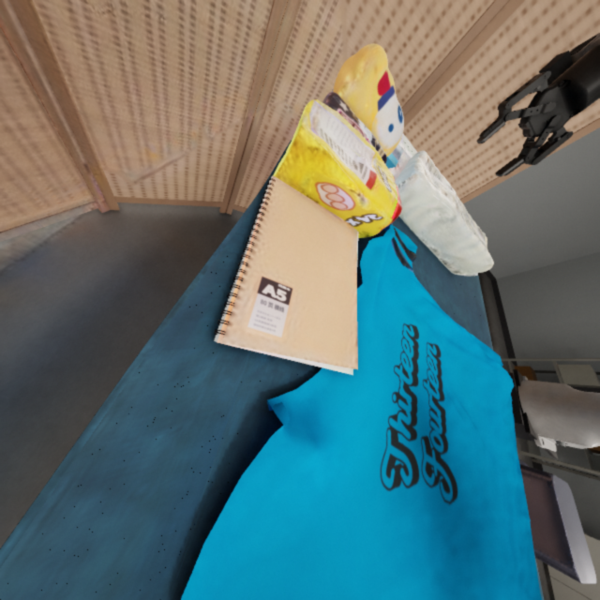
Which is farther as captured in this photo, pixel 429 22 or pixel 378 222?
pixel 429 22

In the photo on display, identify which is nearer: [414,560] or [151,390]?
[151,390]

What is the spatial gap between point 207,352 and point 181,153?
88.3cm

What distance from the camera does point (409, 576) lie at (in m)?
0.185

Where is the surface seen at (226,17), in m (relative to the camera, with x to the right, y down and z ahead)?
(-0.177, -0.678, 0.441)

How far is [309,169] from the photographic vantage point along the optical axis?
0.217m

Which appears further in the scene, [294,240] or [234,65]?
[234,65]

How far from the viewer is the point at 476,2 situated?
47.3cm

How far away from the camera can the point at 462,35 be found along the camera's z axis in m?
0.523

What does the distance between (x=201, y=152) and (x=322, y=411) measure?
3.138 feet

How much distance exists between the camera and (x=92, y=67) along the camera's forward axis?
43.6cm

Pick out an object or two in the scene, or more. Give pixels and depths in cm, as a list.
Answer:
- yellow plush toy [370,97]: 29.8 cm
- white tissue pack [437,221]: 40.8 cm
- brown spiral notebook [316,289]: 21.2 cm

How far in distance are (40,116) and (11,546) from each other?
0.868m

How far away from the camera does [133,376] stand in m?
0.125

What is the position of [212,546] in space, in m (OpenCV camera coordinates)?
(-0.053, 0.148, 0.111)

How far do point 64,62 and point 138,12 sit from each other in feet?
0.671

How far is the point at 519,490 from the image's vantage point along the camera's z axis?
360mm

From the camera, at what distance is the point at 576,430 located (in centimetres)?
44.0
